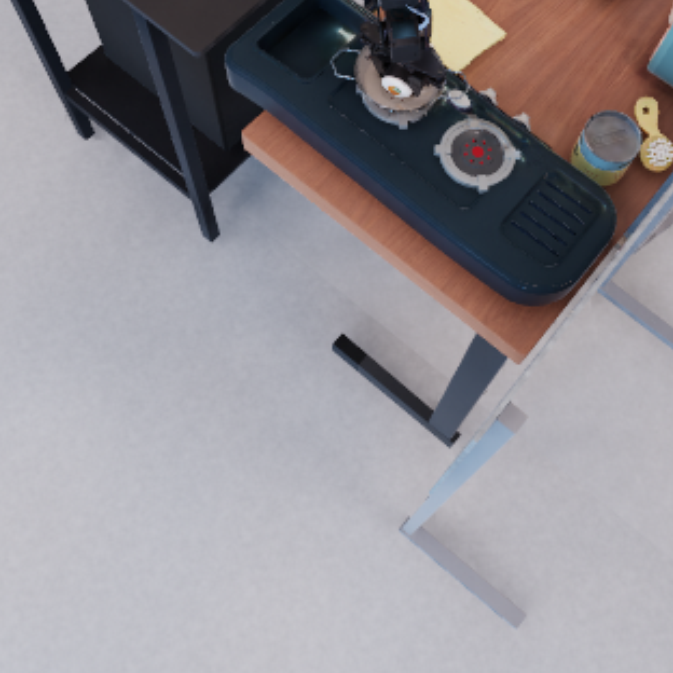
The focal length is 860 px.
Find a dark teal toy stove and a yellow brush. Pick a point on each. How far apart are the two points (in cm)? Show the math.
Dark teal toy stove: pixel (484, 186), depth ≈ 90.7 cm
Yellow brush: pixel (654, 152), depth ≈ 97.9 cm
Offset across the image ≈ 20.4 cm
Depth offset = 97.9 - 90.7 = 7.2 cm
Straight-line distance = √(offset across the image² + depth offset²) = √(20.4² + 7.2²) = 21.6 cm
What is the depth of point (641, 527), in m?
1.567
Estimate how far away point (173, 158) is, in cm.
152.4
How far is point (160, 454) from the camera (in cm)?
151.3
